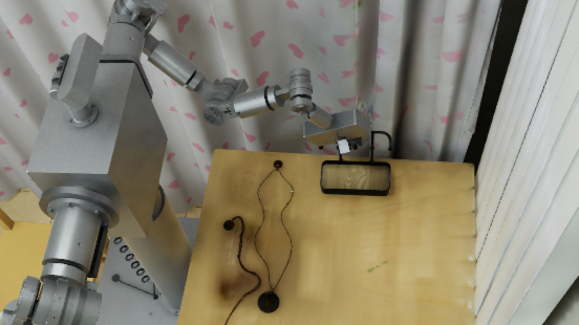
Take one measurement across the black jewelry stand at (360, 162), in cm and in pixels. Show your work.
Actual size ≈ 18.9 cm
Opposite edges: (323, 161), (389, 164)
Apparent size = √((389 - 323)² + (164 - 161)²) = 66 px
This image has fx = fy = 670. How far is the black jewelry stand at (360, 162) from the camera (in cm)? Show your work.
Depth = focal length · actual size / apparent size = 670 · 18.9 / 66 = 191.9 cm
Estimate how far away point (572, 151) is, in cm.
93.9
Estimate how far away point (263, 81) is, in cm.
200.9
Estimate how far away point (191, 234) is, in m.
2.346
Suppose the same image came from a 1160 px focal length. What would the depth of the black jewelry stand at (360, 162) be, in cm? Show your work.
Depth = focal length · actual size / apparent size = 1160 · 18.9 / 66 = 332.2 cm
